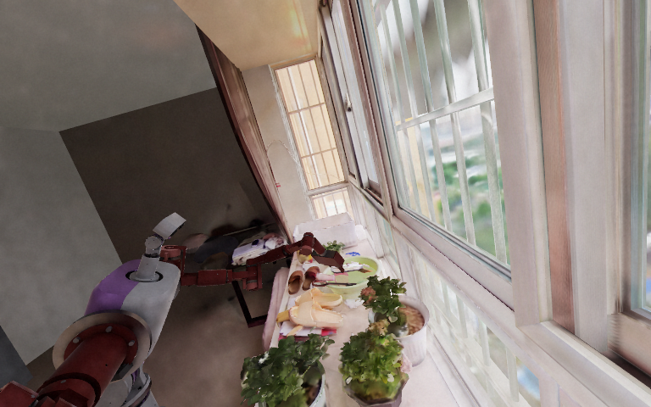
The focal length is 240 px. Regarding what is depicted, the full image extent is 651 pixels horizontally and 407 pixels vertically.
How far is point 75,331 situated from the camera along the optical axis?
51.9cm

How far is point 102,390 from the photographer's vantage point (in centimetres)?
45.0

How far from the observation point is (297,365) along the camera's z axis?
2.311 feet

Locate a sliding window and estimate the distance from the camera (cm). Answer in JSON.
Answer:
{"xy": [342, 90], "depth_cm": 146.1}

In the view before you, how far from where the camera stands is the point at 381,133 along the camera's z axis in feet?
2.678

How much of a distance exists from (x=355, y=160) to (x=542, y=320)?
4.511 ft

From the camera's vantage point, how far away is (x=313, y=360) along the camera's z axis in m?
0.709

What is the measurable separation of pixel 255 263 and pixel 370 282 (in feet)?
2.074

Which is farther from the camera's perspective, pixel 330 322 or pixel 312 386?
pixel 330 322

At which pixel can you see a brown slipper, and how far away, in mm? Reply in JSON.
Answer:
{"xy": [296, 285], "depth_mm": 1622}

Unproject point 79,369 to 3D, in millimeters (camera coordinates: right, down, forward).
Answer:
(-449, 302, 434)

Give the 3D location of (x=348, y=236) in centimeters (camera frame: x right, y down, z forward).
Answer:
(19.4, 27.8, 197.4)

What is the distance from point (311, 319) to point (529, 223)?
41.56 inches

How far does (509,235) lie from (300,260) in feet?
5.667

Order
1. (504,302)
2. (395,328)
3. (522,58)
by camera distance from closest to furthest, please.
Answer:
(522,58) < (504,302) < (395,328)

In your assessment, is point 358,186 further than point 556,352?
Yes

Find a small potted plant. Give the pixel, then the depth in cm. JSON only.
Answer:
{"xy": [366, 362], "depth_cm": 69.7}

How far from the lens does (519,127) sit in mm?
241

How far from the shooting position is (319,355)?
0.740 m

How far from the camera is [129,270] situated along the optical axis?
2.318ft
